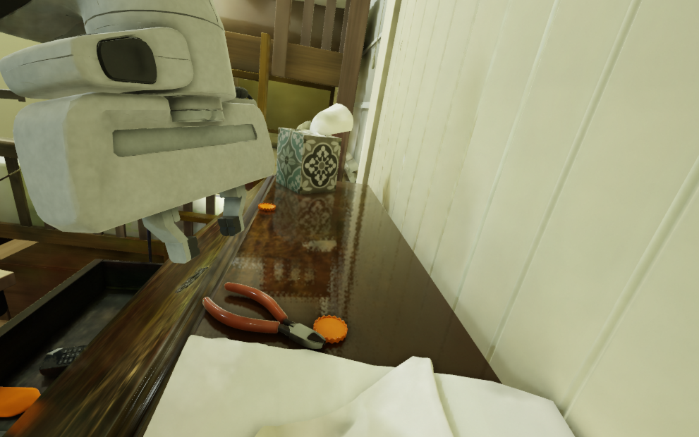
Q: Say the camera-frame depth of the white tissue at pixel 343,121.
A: Roughly 72.4 centimeters.
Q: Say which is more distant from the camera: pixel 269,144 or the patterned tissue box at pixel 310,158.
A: The patterned tissue box at pixel 310,158.
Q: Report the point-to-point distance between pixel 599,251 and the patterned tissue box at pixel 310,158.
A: Roughly 54.5 centimeters.
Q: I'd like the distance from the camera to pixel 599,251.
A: Roughly 21.5 centimeters.
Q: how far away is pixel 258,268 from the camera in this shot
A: Roughly 36.5 centimeters.
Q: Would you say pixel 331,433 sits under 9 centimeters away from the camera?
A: No.
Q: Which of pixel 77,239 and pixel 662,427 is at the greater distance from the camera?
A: Pixel 77,239.
